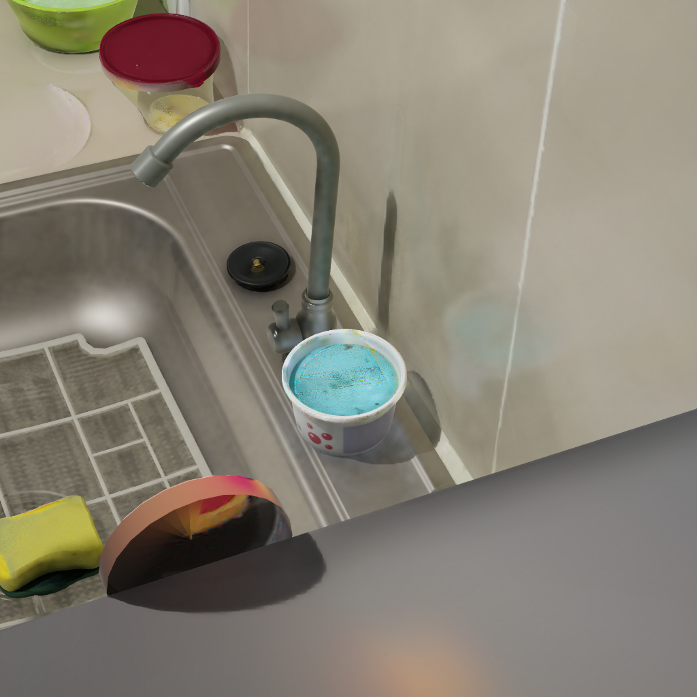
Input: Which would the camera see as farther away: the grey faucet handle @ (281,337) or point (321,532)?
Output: The grey faucet handle @ (281,337), it's more distant.
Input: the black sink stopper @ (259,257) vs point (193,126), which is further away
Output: I'd go with the black sink stopper @ (259,257).
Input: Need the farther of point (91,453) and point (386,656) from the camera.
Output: That would be point (91,453).
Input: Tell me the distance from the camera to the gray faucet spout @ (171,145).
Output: Maybe 1100mm.
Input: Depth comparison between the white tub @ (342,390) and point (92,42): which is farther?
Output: I think point (92,42).
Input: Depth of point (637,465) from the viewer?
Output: It's 577mm away.
